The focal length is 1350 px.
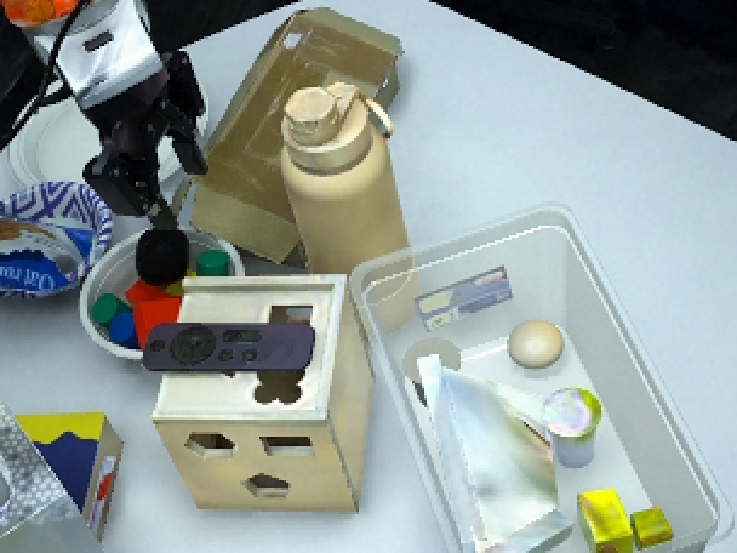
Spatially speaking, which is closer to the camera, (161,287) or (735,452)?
(735,452)

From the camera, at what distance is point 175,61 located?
1.070m

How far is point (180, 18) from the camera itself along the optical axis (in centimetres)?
281.5

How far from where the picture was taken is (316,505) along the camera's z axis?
111.7cm

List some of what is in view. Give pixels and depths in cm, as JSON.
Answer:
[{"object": "wooden shape sorter cube", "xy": [289, 459], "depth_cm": 106.4}, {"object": "black ball", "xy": [166, 251], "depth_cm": 122.6}]

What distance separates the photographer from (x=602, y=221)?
1.275 metres

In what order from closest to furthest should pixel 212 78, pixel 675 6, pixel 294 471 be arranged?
1. pixel 294 471
2. pixel 212 78
3. pixel 675 6

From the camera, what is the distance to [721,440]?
1.110 metres

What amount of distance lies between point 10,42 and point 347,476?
42.6 cm

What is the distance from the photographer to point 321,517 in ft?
3.686

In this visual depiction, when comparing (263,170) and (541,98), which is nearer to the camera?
(263,170)

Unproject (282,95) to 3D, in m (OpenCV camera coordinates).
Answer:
(-0.085, -0.179, 1.342)

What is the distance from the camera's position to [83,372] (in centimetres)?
126.2

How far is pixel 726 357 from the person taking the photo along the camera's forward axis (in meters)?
1.159

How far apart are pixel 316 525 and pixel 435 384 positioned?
0.165m

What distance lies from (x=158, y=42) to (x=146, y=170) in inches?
70.67

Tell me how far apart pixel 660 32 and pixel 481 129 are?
128.6 cm

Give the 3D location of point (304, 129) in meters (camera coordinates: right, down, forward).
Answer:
(-0.050, -0.114, 1.050)
